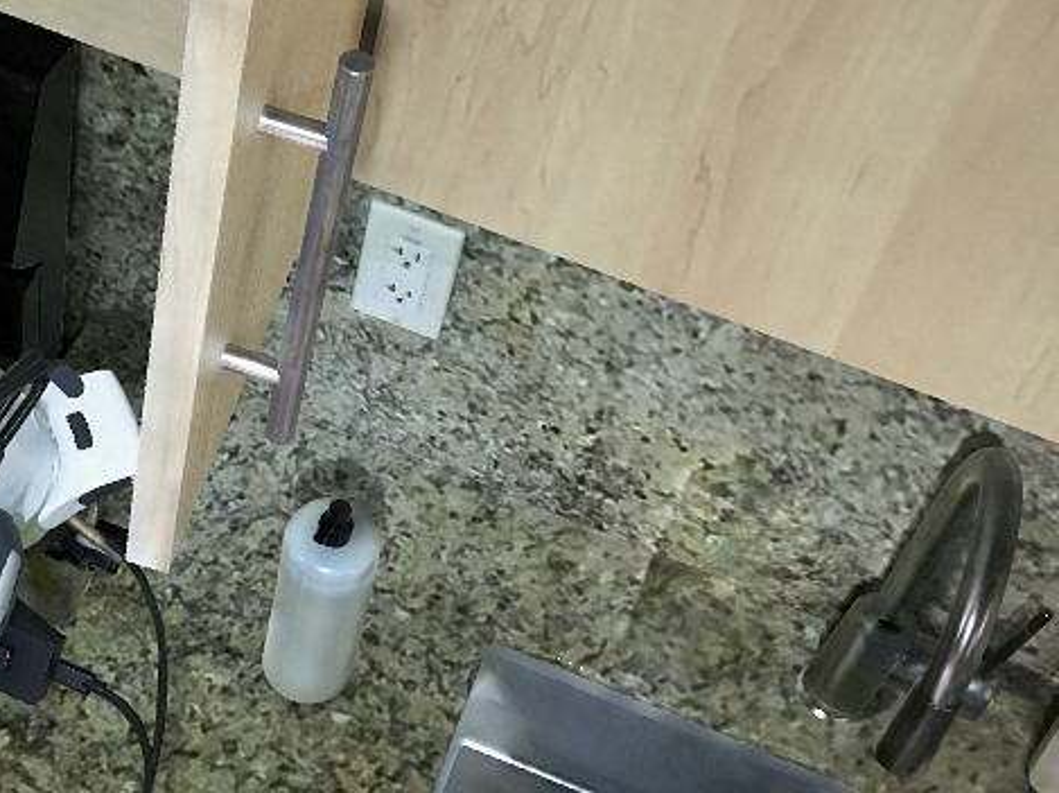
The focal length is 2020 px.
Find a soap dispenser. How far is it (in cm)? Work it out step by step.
Pixel: (333, 622)
Endpoints: (275, 591), (367, 609)
Span in the image = √((367 - 275)² + (609 - 591)²) = 94 px
Physical span ≈ 6.3 cm
Distance from the camera = focal length · physical span / span in the image = 2020 · 6.3 / 94 = 135.4 cm
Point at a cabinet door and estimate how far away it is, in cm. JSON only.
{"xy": [244, 157], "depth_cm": 66.2}
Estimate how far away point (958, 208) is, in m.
0.844
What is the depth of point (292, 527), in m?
1.315
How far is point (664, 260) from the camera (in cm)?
92.6
